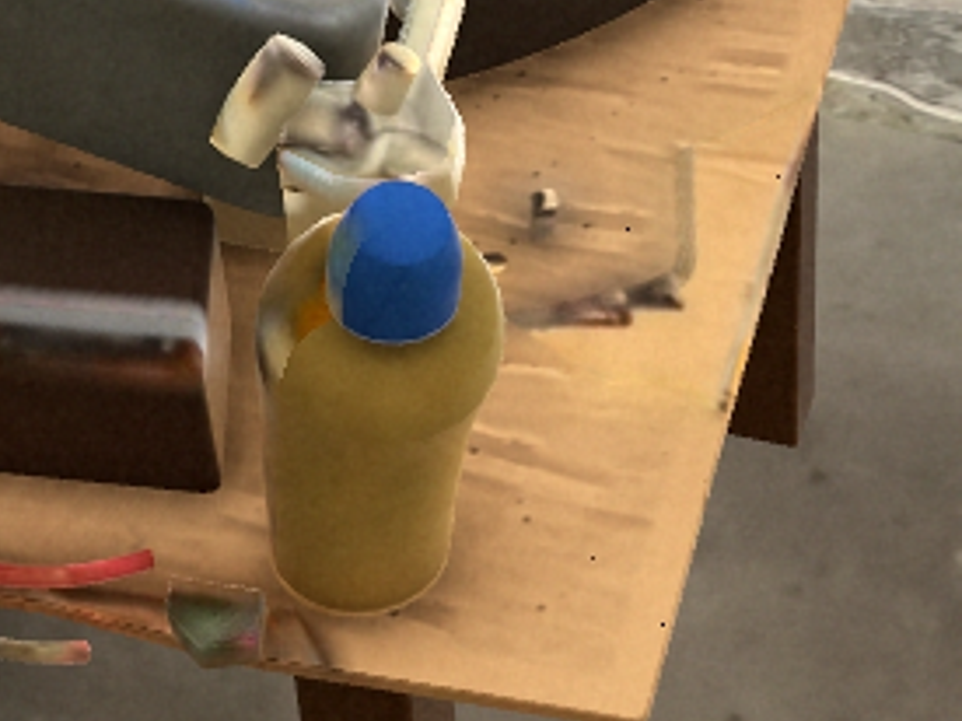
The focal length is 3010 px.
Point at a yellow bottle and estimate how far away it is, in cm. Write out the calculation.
Position in the image: (337, 411)
Opposite edges: (259, 413), (478, 413)
Size in the image = 478 - 259 = 219 px
Physical size ≈ 5.1 cm
Depth = focal length · physical size / size in the image = 3010 · 5.1 / 219 = 70.1 cm
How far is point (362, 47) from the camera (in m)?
0.76
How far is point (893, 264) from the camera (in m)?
1.44
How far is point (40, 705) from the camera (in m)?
1.30
